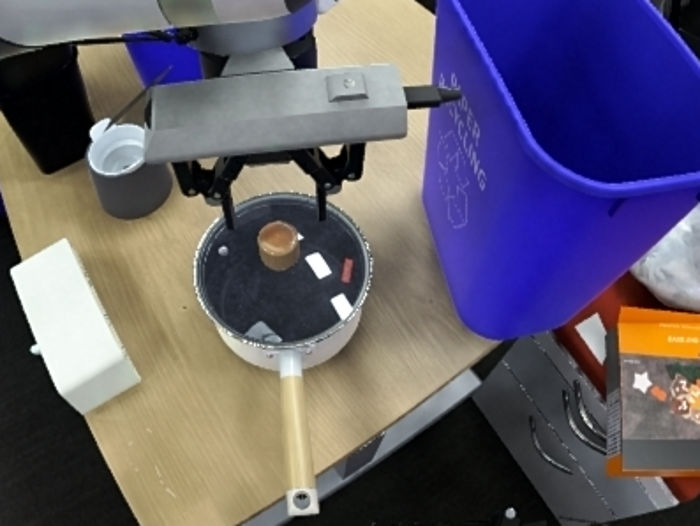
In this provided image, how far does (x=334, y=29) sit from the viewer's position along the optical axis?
0.835 m

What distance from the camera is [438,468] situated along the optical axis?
3.963ft

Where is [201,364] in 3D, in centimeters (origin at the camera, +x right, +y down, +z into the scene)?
(-15.2, 10.7, 55.9)

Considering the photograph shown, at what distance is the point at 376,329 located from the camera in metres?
0.588

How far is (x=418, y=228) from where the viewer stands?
0.652m

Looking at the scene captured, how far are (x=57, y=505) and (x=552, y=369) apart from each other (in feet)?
3.643

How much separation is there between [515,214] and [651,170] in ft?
0.595

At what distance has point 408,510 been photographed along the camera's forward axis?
115.8 centimetres

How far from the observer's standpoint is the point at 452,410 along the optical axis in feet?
4.192

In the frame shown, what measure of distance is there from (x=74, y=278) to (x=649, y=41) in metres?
0.607

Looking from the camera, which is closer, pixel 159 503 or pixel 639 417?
pixel 159 503

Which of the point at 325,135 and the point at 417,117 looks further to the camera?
the point at 417,117

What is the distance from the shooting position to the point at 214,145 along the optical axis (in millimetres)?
259

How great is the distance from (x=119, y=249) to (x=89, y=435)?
2.631ft

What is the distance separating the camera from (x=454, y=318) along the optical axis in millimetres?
597

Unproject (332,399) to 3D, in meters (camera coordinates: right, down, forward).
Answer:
(-0.017, 0.137, 0.548)

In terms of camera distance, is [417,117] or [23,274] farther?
[417,117]
